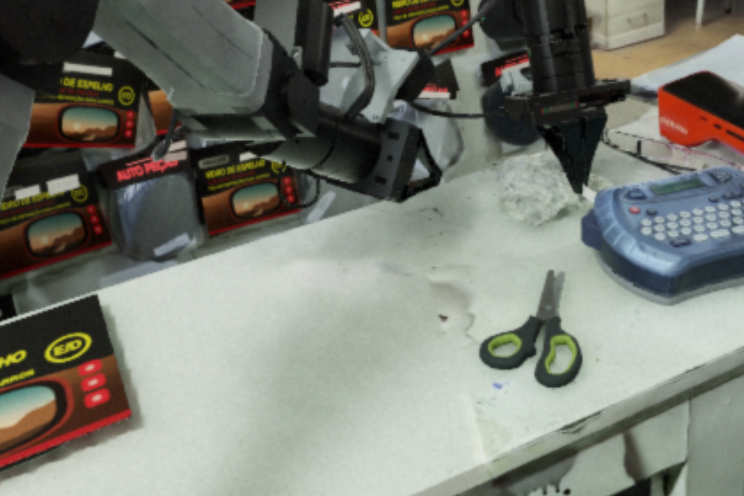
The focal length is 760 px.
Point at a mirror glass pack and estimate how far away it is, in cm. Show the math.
Location: (141, 208)
Edges: (110, 211), (195, 192)
Size in the image = √((195 − 110)² + (211 − 192)²) = 87 px
Real size ≈ 18.1 cm
Distance = focal length × real size / size in the image = 760 × 18.1 / 87 = 158.1 cm
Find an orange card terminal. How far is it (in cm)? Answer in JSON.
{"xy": [737, 118], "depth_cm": 78.6}
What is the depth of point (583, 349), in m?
0.565
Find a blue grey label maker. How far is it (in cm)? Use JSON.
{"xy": [693, 217], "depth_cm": 61.7}
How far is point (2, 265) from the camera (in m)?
1.530
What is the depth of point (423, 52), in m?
0.645
